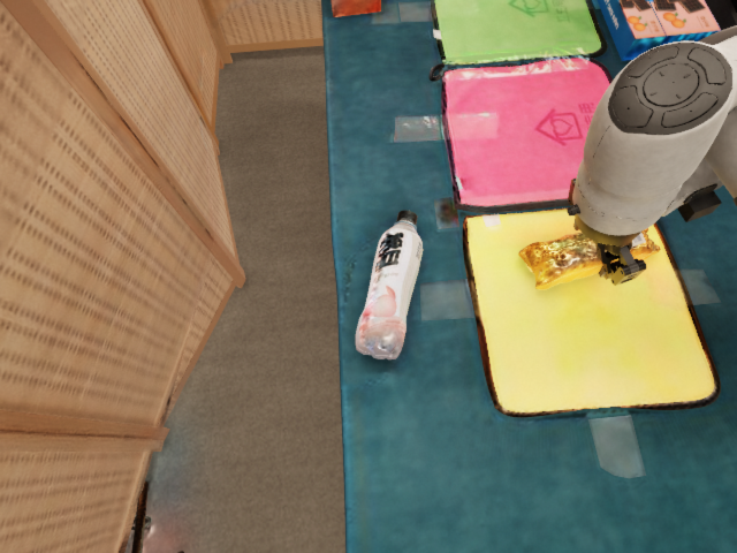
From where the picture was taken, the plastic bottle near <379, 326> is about 0.534 m away.
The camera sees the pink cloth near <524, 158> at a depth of 0.697 m.
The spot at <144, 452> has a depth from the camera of 1.149 m.
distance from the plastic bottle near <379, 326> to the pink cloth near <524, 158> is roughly 0.383 m
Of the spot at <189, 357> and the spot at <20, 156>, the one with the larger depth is the spot at <189, 357>.
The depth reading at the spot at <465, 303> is 0.609 m.
